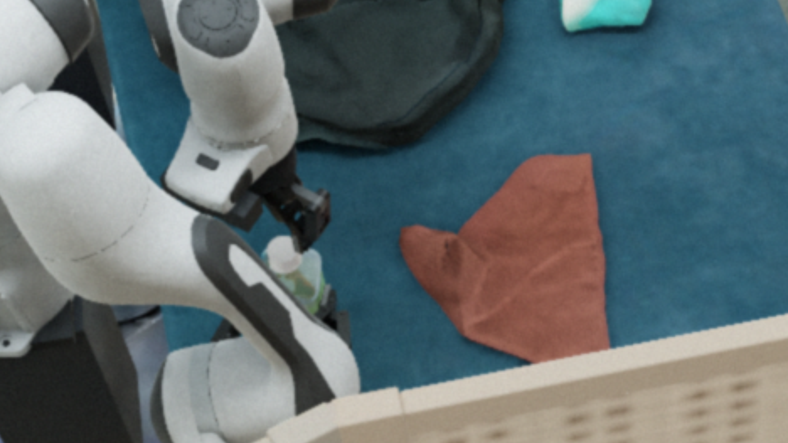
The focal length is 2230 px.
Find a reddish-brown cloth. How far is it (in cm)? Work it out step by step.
Position in the image: (516, 272)
Endpoints: (416, 276), (602, 250)
Span in the image = sqrt((602 - 416)**2 + (276 - 250)**2) = 188 px
Actual span ~ 18.7 cm
Depth = focal length * actual span / span in the image = 2230 * 18.7 / 188 = 221.8 cm
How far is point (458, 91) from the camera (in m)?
2.361
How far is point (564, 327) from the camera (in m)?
2.210
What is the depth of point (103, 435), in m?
2.529
